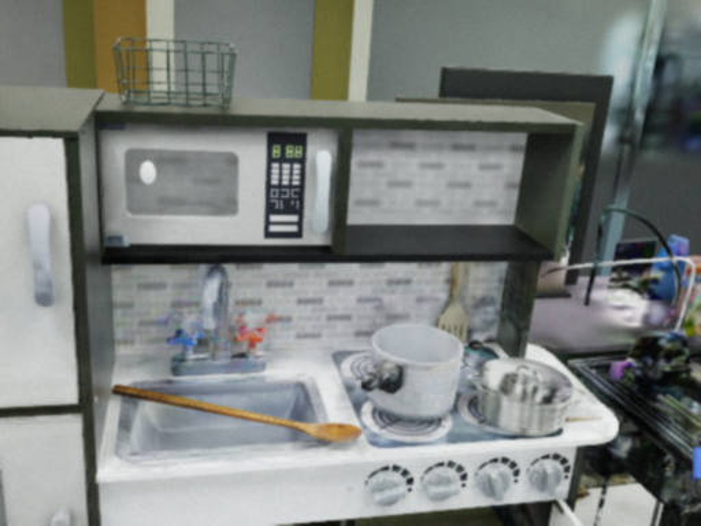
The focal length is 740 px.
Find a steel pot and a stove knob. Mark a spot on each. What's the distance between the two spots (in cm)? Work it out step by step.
Steel pot: at (531, 417), depth ≈ 90.5 cm
Stove knob: at (386, 488), depth ≈ 89.0 cm
Difference across the image ≈ 19.7 cm
Depth difference = 90.5 - 89.0 = 1.5 cm
Total distance = √(difference across the image² + depth difference²) = √(19.7² + 1.5²) = 19.8 cm
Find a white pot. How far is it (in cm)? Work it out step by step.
Pixel: (414, 370)
Edges: (369, 363), (458, 381)
Apparent size = √((458 - 369)² + (381 - 363)²) = 91 px
Actual size ≈ 11.6 cm
Depth = focal length · actual size / apparent size = 740 · 11.6 / 91 = 94.3 cm
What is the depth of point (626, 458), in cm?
112.9
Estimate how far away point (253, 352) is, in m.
1.022
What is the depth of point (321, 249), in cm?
94.2
